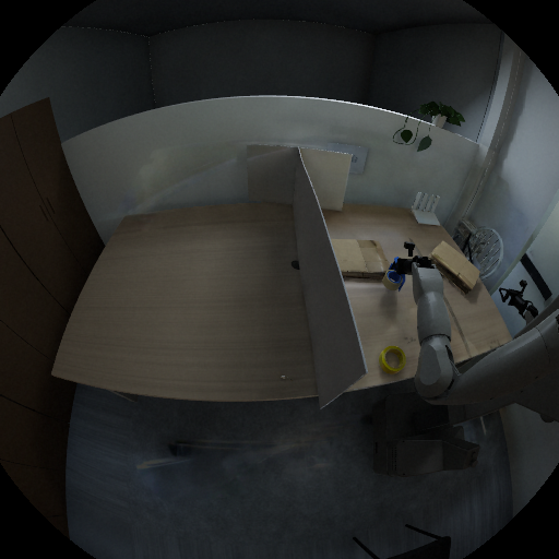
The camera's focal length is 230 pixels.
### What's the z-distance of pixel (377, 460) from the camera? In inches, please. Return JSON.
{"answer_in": 37.7}

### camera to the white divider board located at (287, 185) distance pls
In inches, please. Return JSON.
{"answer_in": 53.1}

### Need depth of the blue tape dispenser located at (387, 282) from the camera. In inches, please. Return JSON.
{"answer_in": 36.5}

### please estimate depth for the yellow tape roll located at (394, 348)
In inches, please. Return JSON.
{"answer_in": 30.8}

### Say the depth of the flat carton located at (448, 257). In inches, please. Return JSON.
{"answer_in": 43.9}

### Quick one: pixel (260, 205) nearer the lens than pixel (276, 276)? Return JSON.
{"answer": false}

